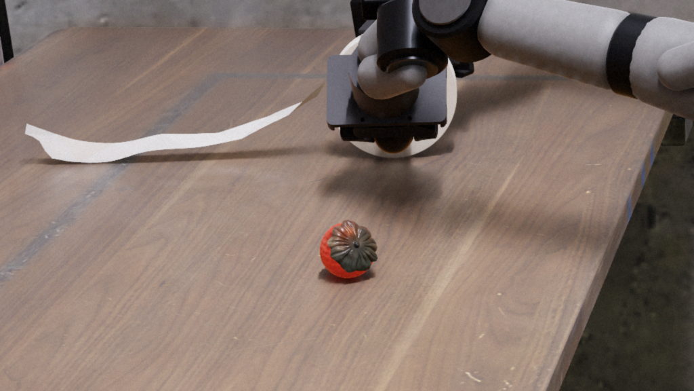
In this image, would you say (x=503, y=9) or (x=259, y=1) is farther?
(x=259, y=1)

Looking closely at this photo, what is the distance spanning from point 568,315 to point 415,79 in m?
0.269

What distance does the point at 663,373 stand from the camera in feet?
9.183

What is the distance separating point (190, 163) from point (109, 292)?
0.364 metres

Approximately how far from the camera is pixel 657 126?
2297 mm

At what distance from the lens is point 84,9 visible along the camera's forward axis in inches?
111.53

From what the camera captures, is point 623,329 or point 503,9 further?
point 623,329

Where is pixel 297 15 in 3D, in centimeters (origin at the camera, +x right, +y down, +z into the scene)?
(-5.6, -20.4, 277.8)

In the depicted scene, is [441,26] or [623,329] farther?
[623,329]

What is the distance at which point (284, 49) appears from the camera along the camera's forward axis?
2676 mm

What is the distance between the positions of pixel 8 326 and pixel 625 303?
3.650 feet

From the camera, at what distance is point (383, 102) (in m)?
2.038

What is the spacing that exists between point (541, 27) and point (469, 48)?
0.079 m

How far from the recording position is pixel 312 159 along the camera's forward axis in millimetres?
2241

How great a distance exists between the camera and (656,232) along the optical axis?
108.44 inches

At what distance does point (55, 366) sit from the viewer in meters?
1.744

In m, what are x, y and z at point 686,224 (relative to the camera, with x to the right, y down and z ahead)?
(0.381, 0.032, 2.744)
